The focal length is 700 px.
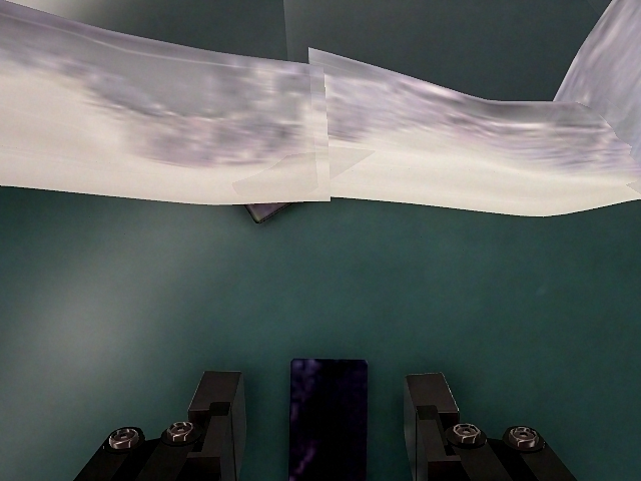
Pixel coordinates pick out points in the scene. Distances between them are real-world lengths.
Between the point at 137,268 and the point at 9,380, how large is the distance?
0.128ft

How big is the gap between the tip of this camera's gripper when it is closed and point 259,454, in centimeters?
2.0

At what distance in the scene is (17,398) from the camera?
6.38 inches

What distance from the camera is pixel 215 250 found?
0.164 metres

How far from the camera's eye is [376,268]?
0.537 feet

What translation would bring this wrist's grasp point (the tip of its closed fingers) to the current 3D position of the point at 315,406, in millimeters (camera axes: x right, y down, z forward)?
(-2, 1, 3)

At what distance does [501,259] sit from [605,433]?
0.046 metres

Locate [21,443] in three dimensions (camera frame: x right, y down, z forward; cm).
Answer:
(-6.9, 4.7, 16.1)

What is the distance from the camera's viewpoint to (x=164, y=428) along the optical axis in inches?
6.34

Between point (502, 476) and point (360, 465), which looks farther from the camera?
point (360, 465)

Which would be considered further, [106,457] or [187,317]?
[187,317]

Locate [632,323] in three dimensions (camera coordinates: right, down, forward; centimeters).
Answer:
(7.2, 1.9, 16.2)

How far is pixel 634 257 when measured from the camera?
16.3 cm

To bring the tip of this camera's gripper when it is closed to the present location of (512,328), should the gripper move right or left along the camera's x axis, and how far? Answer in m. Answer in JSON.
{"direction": "right", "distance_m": 0.043}

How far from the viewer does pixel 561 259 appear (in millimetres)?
163

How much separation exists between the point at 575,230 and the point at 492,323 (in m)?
0.029

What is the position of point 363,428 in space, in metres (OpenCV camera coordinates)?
(0.010, 0.042, 0.158)

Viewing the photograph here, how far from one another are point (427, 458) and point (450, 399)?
22mm

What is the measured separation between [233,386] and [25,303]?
57mm

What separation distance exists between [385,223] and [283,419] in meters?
0.051

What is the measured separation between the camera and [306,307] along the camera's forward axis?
16.3 cm

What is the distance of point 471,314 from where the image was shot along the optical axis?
162 millimetres

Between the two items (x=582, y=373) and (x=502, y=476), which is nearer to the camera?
(x=502, y=476)

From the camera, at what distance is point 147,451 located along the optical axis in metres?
0.127
